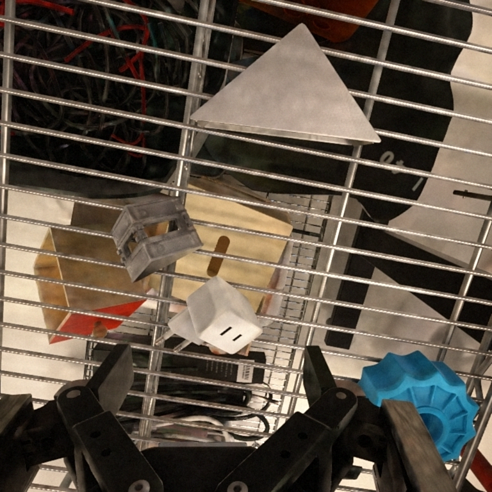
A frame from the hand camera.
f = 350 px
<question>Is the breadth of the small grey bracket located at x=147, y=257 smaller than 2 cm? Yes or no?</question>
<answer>No</answer>
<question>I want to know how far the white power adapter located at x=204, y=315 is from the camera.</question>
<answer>21 cm</answer>
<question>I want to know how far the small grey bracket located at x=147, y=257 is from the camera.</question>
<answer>21 cm</answer>
